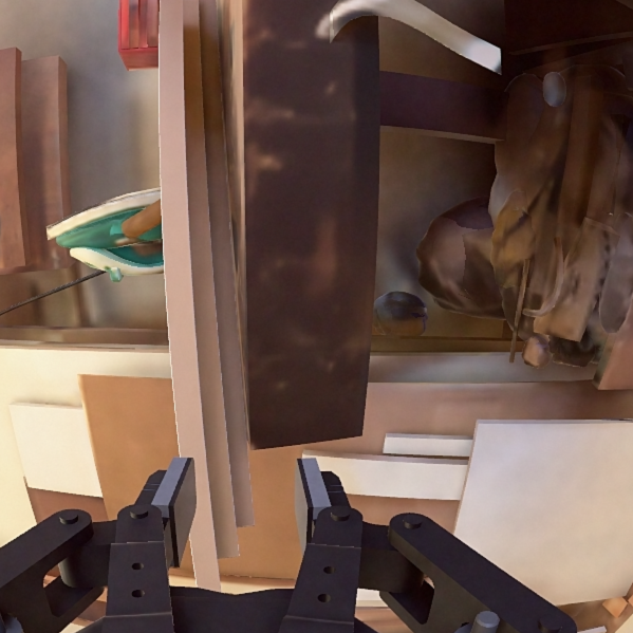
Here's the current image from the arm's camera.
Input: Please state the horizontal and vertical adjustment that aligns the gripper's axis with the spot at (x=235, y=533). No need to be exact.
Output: Left by 1 cm; down by 10 cm.
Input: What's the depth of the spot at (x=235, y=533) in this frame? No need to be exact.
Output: About 29 cm.
